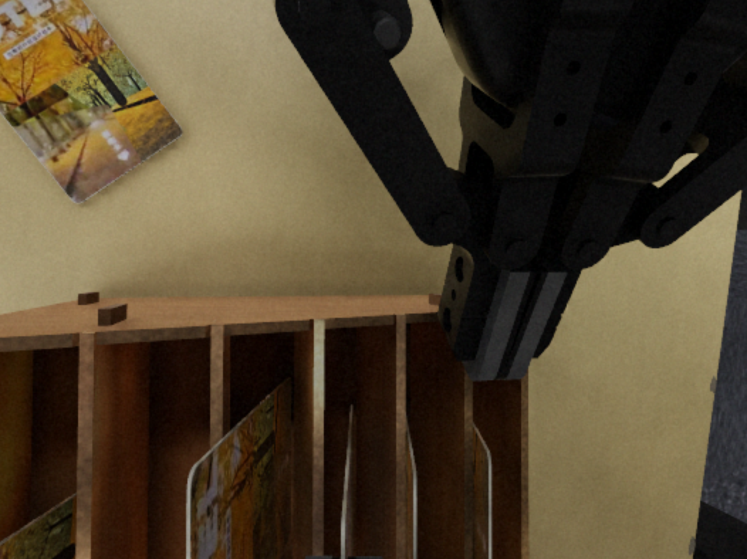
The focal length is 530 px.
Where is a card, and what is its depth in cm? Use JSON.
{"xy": [219, 534], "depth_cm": 10.9}
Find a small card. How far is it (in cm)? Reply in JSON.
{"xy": [112, 131], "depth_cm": 22.2}
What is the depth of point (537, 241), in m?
0.12
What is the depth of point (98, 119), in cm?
22.1
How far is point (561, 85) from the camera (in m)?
0.09
